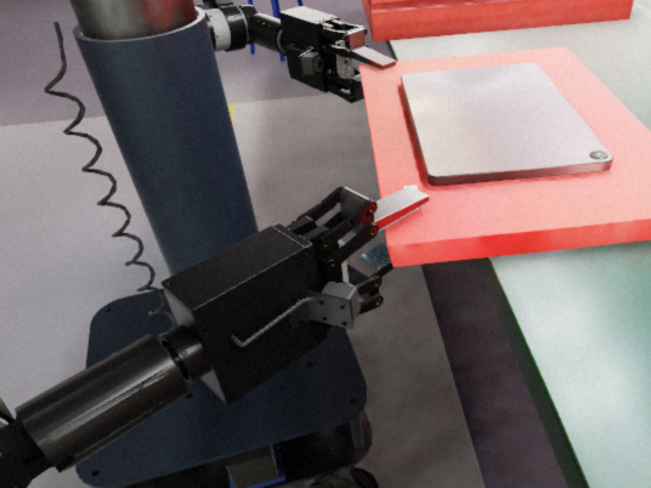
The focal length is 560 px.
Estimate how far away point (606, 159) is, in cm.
49.2
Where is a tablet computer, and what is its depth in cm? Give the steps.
Position in the image: (508, 132)
Endpoints: (414, 130), (580, 115)
Apparent size = sqrt((580 - 414)**2 + (130 - 115)**2) = 167 px
Physical size ~ 16.8 cm
Distance from the camera = focal length * physical size / apparent size = 560 * 16.8 / 167 = 56.3 cm
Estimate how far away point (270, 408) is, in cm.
96.5
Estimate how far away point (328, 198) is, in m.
0.42
